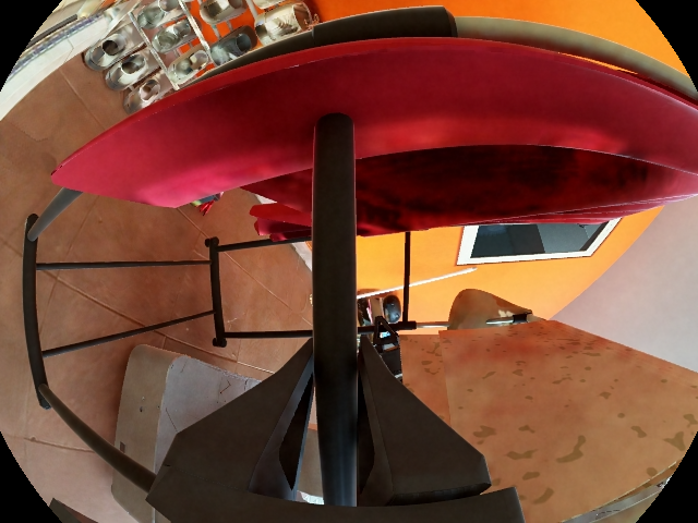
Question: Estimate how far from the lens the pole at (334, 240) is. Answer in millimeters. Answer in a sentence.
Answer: Looking through the camera, the pole at (334, 240) is about 87 mm away.

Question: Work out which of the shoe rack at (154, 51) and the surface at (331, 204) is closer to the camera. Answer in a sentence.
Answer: Out of the shoe rack at (154, 51) and the surface at (331, 204), closest to the camera is the surface at (331, 204).

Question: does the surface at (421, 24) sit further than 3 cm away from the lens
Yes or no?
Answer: yes

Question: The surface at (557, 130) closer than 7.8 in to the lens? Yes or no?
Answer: yes

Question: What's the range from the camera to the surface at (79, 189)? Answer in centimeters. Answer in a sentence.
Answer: Seen from the camera, the surface at (79, 189) lies at a depth of 9.6 cm.

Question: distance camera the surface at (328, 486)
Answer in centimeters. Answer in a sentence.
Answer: Along the camera's viewing axis, the surface at (328, 486) is 8.3 cm out.

